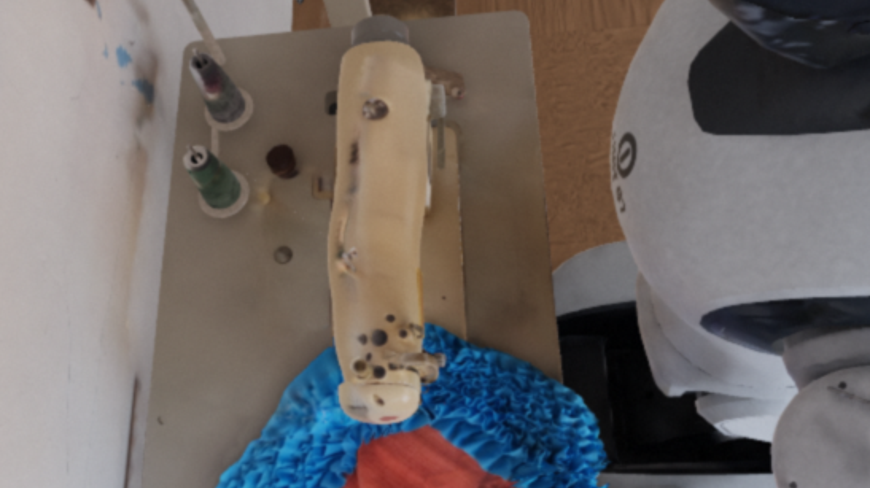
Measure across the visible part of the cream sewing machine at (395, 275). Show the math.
Actual size ≈ 44.8 cm
Opposite edges: (383, 41), (403, 421)
Apparent size = √((403 - 383)² + (421 - 41)²) = 381 px
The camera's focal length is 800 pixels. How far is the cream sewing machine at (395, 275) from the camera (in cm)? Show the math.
Distance = focal length · actual size / apparent size = 800 · 44.8 / 381 = 94.1 cm
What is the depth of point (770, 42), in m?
0.416
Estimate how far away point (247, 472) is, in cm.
100.7
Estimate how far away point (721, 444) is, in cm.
154.1
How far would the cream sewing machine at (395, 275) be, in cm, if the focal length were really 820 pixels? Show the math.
Distance = focal length · actual size / apparent size = 820 · 44.8 / 381 = 96.4 cm
